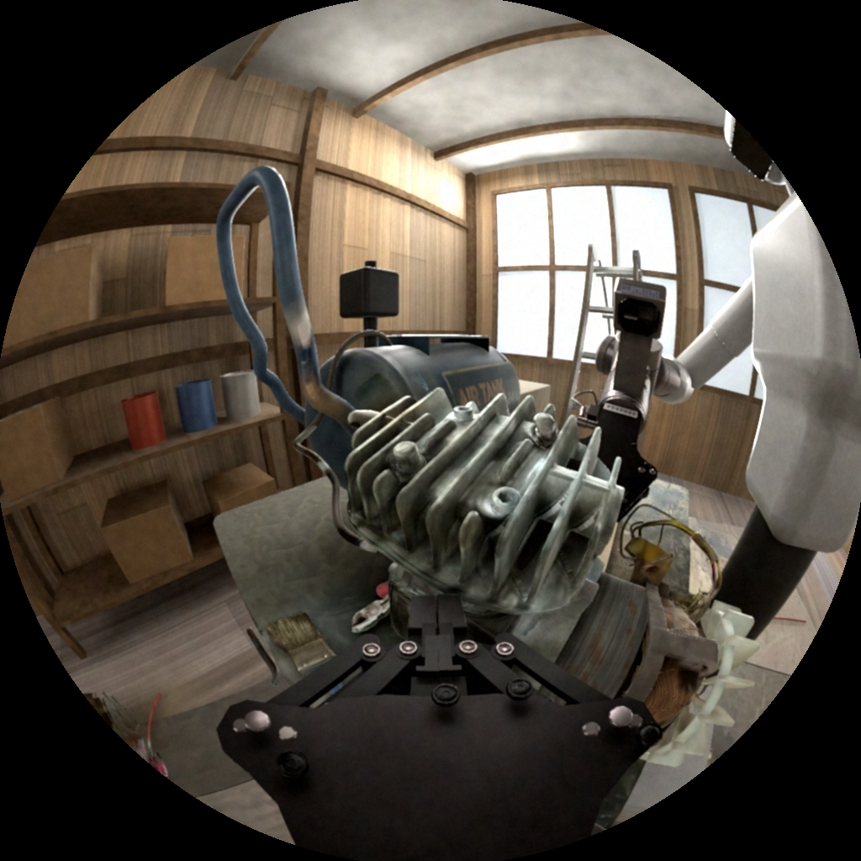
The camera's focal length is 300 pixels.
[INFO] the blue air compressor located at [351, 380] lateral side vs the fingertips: left
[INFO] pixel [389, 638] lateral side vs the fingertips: left
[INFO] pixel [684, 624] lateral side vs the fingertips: right
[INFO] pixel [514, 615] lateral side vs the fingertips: right
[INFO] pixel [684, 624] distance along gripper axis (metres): 0.009
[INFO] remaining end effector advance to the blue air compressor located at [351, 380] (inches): 10.3
